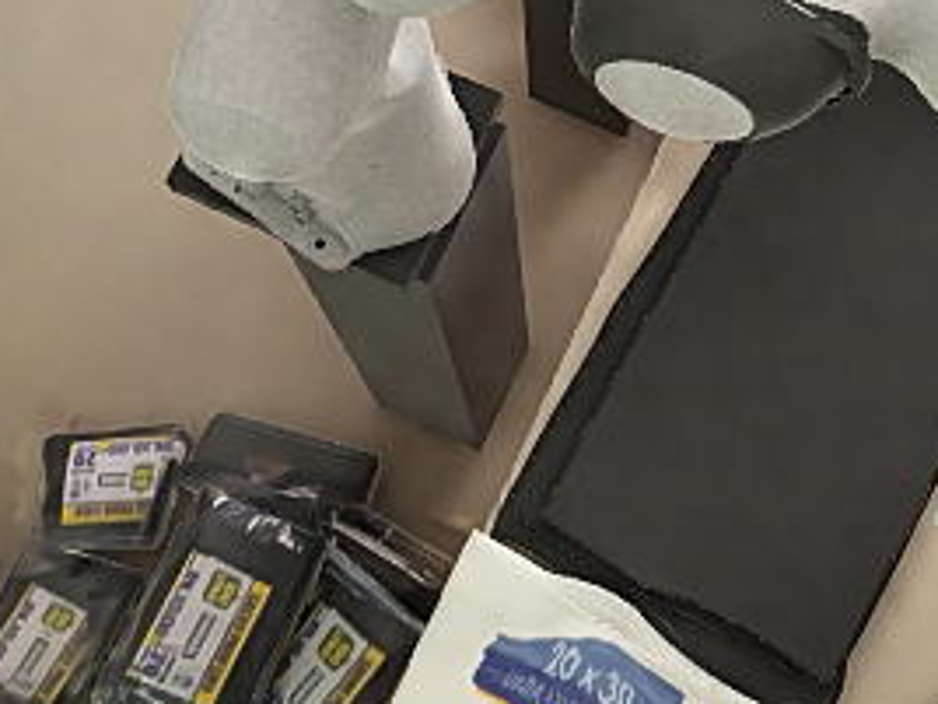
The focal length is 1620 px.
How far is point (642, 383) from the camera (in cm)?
116.5
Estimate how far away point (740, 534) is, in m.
1.13
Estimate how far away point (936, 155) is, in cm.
122.5
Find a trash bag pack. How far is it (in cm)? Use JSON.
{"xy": [208, 656], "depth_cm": 166.7}
